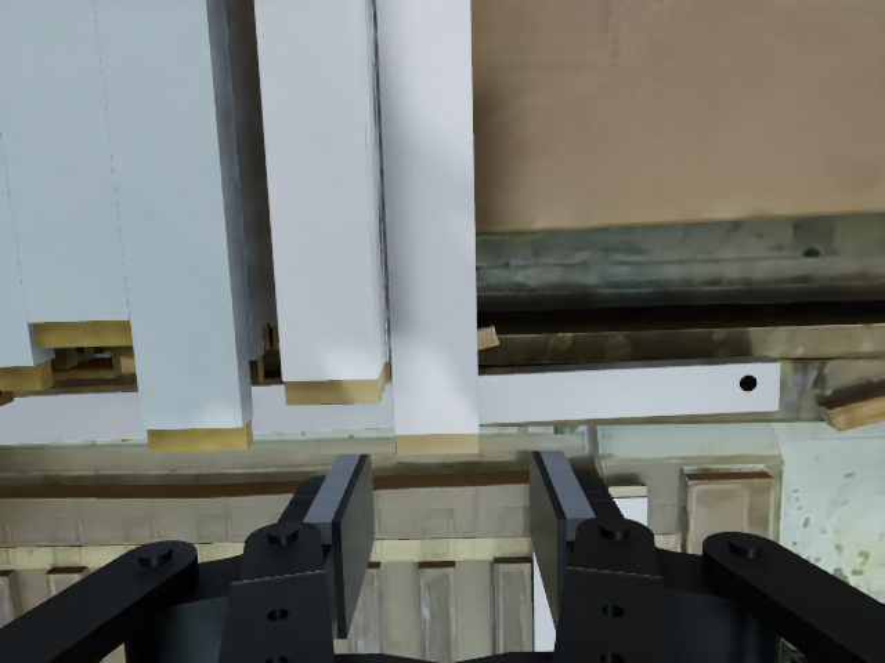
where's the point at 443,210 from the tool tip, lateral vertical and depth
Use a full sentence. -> Relative to the gripper's fingertips, the point at 443,210 is positioned 0.002 m left, 0.063 m up and 0.034 m forward.
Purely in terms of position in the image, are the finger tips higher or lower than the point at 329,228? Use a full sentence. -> The finger tips are lower in the image.
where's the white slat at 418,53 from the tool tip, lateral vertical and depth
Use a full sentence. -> Relative to the gripper's fingertips, the white slat at 418,53 is positioned 0.008 m left, 0.100 m up and 0.034 m forward.
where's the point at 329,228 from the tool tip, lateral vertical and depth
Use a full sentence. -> Relative to the gripper's fingertips, the point at 329,228 is positioned 0.027 m left, 0.059 m up and 0.015 m forward.
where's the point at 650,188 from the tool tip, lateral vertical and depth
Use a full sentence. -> Relative to the gripper's fingertips, the point at 650,188 is positioned 0.062 m right, 0.069 m up and 0.081 m forward.
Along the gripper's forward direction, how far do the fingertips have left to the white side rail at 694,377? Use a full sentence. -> Ignoring sideways offset, the white side rail at 694,377 is ahead of the fingertips along the tool axis by 0.164 m.
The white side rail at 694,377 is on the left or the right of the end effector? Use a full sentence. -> In this image, the white side rail at 694,377 sits on the gripper's right.
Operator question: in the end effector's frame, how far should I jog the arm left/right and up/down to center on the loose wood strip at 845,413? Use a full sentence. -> The in-plane displacement from the gripper axis to the loose wood strip at 845,413 amounts to 0.187 m right and 0.033 m down.
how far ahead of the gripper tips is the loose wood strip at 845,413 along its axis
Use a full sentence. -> The forward distance from the fingertips along the tool axis to the loose wood strip at 845,413 is 0.178 m.
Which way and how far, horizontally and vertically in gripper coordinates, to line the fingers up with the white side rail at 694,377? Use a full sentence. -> To center the white side rail at 694,377 on the tool axis, the gripper moves 0.109 m right and 0.012 m down.
